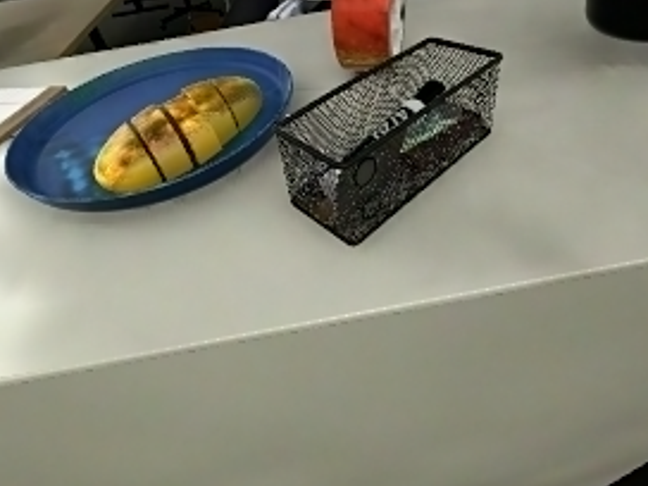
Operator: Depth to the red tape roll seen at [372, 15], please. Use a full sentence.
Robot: The distance from the camera to the red tape roll seen at [372, 15] is 29.8 cm.
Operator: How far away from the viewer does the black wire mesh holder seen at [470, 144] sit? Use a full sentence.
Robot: Looking through the camera, the black wire mesh holder seen at [470, 144] is about 27.5 cm away.
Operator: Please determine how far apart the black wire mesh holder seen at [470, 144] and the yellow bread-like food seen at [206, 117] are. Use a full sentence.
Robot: The real-world distance between the black wire mesh holder seen at [470, 144] and the yellow bread-like food seen at [206, 117] is approximately 19.9 cm.
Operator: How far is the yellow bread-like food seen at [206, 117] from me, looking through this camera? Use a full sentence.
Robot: From the viewpoint of this photo, the yellow bread-like food seen at [206, 117] is 29.2 cm away.
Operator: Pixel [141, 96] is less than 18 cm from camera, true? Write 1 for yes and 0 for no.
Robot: 0
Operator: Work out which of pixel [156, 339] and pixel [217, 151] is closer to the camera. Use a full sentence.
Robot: Looking at pixel [156, 339] and pixel [217, 151], what sits nearer the lens is pixel [156, 339].
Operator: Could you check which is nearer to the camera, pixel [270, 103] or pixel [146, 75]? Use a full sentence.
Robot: In the depth comparison of pixel [270, 103] and pixel [146, 75], the closer one is pixel [270, 103].
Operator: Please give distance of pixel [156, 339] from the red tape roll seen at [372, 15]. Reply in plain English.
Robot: Straight-line distance, pixel [156, 339] to the red tape roll seen at [372, 15]: 28.1 cm.
